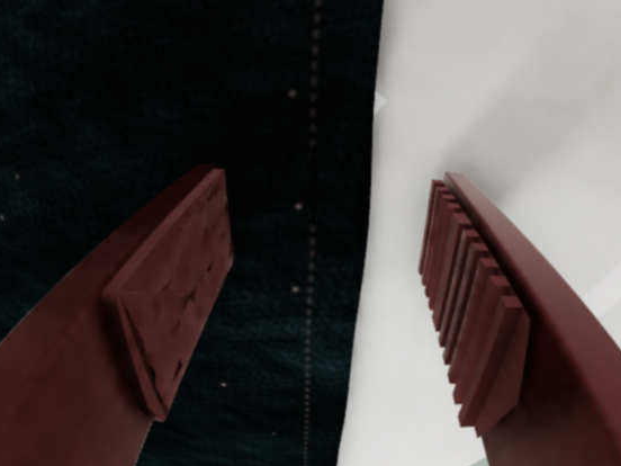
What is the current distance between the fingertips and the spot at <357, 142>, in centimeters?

around 1.6 cm

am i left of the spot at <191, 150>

nope

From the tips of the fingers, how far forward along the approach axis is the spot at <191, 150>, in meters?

around 0.006 m

